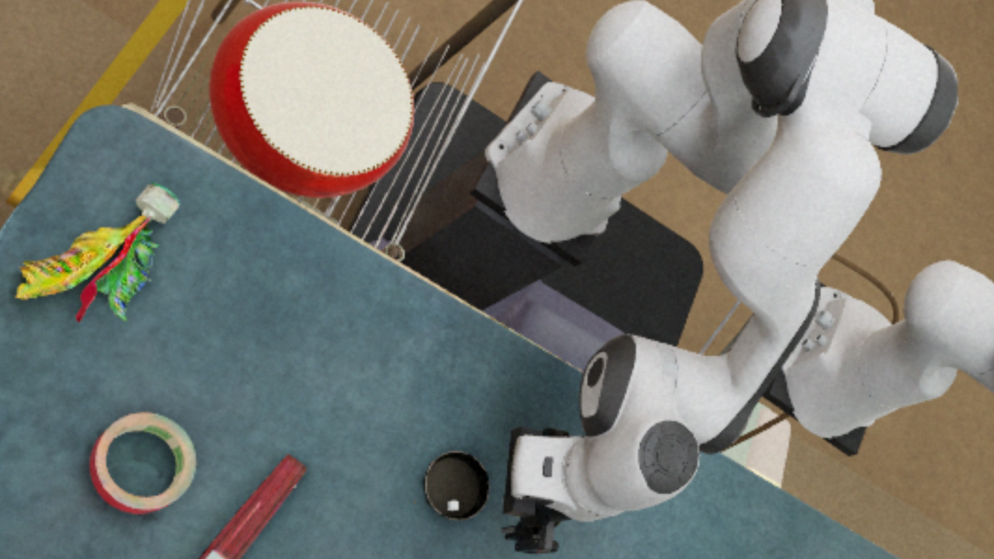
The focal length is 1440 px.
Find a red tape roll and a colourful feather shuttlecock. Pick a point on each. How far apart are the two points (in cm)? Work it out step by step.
Red tape roll: pixel (178, 489), depth ≈ 150.3 cm
Colourful feather shuttlecock: pixel (81, 261), depth ≈ 153.2 cm
Gap across the image ≈ 26.4 cm
Depth gap = 153.2 - 150.3 = 2.9 cm
Straight-line distance = √(gap across the image² + depth gap²) = √(26.4² + 2.9²) = 26.6 cm
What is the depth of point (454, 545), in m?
1.71
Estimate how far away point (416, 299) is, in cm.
175.4
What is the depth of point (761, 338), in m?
1.44
